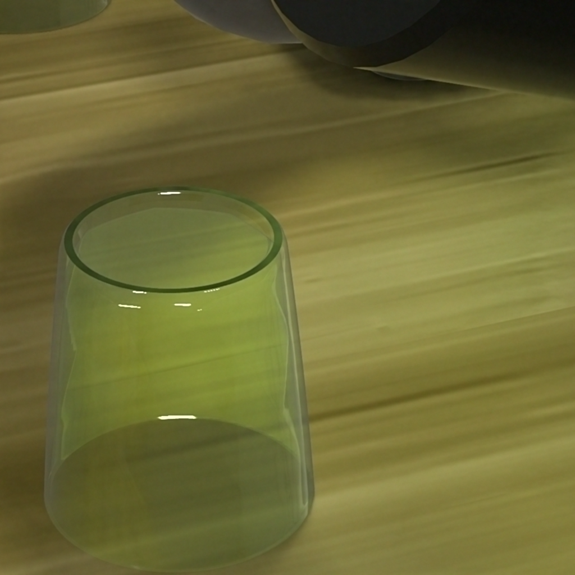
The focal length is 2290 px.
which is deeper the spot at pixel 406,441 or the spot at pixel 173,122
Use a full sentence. Between the spot at pixel 406,441 and the spot at pixel 173,122, the greater distance from the camera belongs to the spot at pixel 173,122.
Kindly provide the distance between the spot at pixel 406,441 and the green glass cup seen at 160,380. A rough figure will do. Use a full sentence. The real-world distance between the spot at pixel 406,441 and the green glass cup seen at 160,380 is approximately 10 cm.
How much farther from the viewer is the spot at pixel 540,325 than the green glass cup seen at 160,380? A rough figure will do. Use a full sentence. Compared with the green glass cup seen at 160,380, the spot at pixel 540,325 is farther from the lens by 13 cm.
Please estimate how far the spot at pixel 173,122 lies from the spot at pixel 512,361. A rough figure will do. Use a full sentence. Taking depth into account, the spot at pixel 173,122 and the spot at pixel 512,361 are 19 cm apart.
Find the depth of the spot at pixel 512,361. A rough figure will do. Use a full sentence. Along the camera's viewing axis, the spot at pixel 512,361 is 66 cm out.
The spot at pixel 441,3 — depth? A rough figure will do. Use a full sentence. The distance between the lens and the spot at pixel 441,3 is 35 cm.
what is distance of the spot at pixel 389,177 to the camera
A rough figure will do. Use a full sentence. The spot at pixel 389,177 sits 76 cm from the camera.
